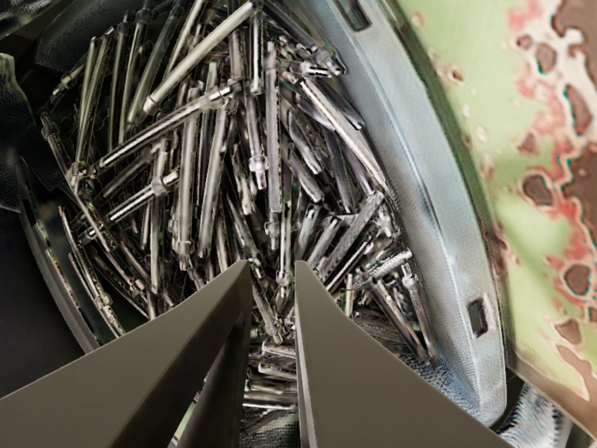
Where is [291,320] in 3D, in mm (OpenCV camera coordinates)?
(-4, 55, 163)

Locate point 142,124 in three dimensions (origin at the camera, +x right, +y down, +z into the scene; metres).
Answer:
(-0.074, -0.047, 0.121)

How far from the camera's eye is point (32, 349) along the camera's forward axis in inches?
3.66

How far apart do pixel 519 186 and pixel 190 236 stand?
0.424 feet

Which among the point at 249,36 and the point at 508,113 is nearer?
the point at 508,113

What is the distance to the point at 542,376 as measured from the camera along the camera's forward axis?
0.090 metres

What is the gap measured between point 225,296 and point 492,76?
0.096 meters

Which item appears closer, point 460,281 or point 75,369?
point 75,369

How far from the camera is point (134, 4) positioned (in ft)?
0.331

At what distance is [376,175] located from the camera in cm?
14.3

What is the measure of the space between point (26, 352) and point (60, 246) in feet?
0.189

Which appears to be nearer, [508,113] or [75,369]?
[75,369]

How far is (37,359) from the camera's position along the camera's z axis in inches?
3.67

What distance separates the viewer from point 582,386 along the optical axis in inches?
2.46

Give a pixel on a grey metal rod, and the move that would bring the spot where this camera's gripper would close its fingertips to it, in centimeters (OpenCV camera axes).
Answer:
(275, 166), offset (-0.3, -4.0, 4.2)

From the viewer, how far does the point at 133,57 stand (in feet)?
0.340

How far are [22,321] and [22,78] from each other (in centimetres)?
12.6

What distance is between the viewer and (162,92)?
0.110 m
